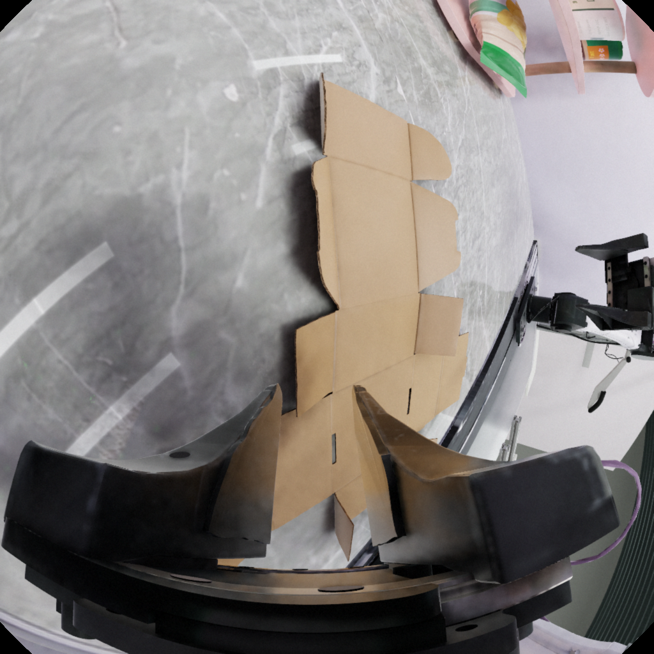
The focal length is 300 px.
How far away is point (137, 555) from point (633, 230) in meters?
1.055

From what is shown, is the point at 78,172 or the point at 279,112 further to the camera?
the point at 279,112

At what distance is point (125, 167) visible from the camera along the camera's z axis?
0.326ft

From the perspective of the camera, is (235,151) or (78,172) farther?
(235,151)

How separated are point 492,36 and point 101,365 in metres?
0.572

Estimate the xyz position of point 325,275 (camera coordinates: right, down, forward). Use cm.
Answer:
(-0.1, -2.6, 15.1)

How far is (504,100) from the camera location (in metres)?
0.465

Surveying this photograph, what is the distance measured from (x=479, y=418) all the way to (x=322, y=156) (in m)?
0.521

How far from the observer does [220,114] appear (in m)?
0.122

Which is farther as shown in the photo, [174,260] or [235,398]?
[235,398]

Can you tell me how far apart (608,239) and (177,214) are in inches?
40.24

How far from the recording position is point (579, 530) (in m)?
0.020

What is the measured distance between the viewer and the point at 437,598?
0.020 meters

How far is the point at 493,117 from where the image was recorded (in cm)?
40.3

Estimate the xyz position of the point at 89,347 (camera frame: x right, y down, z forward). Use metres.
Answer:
(-0.103, 0.009, 0.103)

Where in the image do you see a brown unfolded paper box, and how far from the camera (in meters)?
(365, 261), 0.205 meters

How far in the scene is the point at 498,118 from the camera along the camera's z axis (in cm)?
42.6

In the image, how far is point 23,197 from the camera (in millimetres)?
70
